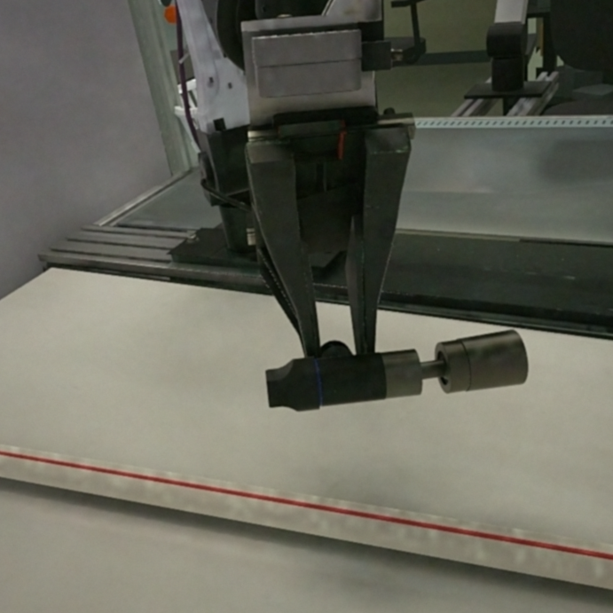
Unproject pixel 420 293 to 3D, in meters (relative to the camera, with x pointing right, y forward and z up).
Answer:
(0.106, 0.655, 0.012)

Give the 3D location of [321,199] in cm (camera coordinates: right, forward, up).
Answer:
(0.8, 36.7, 5.6)

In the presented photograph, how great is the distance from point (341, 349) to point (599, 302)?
0.317 m

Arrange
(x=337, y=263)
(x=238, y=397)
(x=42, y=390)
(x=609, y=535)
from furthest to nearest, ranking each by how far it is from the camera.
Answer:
(x=337, y=263) > (x=42, y=390) > (x=238, y=397) > (x=609, y=535)

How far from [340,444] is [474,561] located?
139mm

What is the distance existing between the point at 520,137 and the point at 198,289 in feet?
1.741

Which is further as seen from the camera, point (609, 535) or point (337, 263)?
point (337, 263)

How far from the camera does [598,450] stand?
45.0cm

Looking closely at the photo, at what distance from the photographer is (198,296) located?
72.0cm

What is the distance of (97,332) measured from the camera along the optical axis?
687mm

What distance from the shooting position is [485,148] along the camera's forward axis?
3.170 feet

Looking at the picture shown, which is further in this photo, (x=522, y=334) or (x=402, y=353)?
(x=522, y=334)

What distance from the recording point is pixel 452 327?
0.598 m

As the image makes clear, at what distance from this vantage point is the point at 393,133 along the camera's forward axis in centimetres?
32.7

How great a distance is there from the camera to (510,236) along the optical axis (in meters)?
0.725

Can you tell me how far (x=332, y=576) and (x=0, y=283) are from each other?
0.617 metres

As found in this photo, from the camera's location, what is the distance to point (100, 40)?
0.939m
